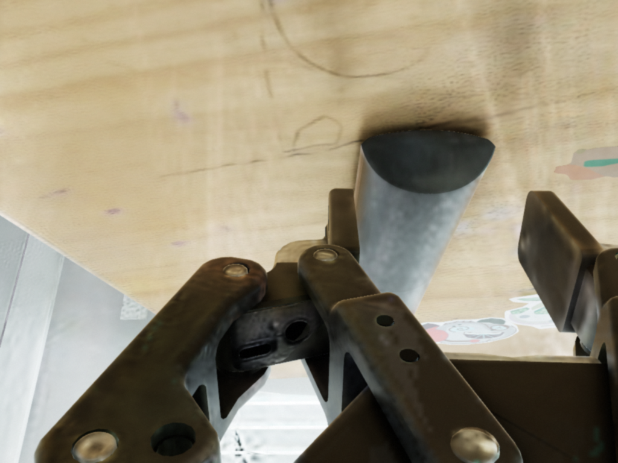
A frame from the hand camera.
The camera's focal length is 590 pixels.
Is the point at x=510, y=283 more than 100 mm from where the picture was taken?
Yes
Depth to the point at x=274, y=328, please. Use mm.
120 mm
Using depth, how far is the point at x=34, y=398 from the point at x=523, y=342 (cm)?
142.1 cm
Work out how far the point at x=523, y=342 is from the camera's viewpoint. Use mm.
350 mm
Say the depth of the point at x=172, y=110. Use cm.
16.3 cm
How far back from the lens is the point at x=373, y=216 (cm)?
18.7 cm
